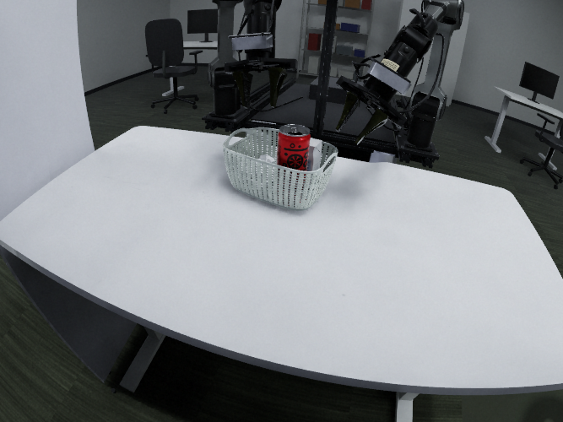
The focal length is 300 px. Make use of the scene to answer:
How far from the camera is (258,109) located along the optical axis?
108.2 centimetres

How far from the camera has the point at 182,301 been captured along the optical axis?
0.39m

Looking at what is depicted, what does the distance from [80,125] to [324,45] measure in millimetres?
718

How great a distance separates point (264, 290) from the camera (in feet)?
1.35

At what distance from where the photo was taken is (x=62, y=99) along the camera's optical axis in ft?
1.92

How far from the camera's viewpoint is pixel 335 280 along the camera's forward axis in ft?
1.42

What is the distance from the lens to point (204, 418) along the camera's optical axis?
840mm

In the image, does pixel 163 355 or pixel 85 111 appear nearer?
pixel 85 111

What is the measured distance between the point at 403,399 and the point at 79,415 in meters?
1.18

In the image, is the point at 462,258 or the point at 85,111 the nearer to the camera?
the point at 462,258

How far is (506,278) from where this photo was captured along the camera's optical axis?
0.43 meters

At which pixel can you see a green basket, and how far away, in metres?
[262, 194], 0.568 metres

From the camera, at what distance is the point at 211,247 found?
0.47 m

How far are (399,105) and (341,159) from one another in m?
0.92

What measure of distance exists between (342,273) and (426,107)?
552mm

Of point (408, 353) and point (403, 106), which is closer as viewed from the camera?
point (408, 353)

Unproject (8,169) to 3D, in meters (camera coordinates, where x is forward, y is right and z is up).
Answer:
(0.473, -0.611, 0.083)

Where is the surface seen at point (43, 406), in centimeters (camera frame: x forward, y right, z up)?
(72.4, -91.7, -75.2)
